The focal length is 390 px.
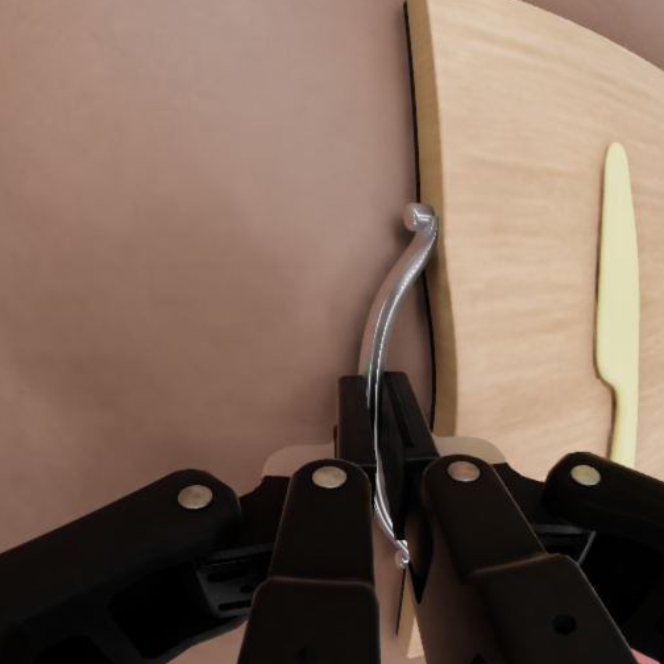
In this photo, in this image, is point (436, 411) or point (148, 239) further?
point (436, 411)

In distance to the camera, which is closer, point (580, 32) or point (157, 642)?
point (157, 642)

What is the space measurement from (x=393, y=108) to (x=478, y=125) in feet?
0.078

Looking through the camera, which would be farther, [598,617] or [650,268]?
[650,268]

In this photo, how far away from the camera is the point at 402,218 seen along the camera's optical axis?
0.097 meters

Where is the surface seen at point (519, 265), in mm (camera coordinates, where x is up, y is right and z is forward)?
(16, 47, 90)

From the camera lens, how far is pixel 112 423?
94mm

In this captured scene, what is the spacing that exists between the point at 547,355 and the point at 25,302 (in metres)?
0.144

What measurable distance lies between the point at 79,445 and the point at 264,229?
0.266ft

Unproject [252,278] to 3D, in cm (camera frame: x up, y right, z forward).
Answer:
(1.3, -2.0, 9.3)

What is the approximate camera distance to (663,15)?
0.324ft

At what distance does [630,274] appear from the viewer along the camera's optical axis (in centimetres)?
9.5

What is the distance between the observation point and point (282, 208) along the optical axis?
0.091 metres

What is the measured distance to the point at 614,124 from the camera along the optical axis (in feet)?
0.286

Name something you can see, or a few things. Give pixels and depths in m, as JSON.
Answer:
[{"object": "pale yellow knife", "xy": [611, 351], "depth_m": 0.099}]

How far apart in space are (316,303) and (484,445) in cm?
5.3

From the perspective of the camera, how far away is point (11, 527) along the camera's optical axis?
0.307ft

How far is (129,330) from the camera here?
9.0 cm
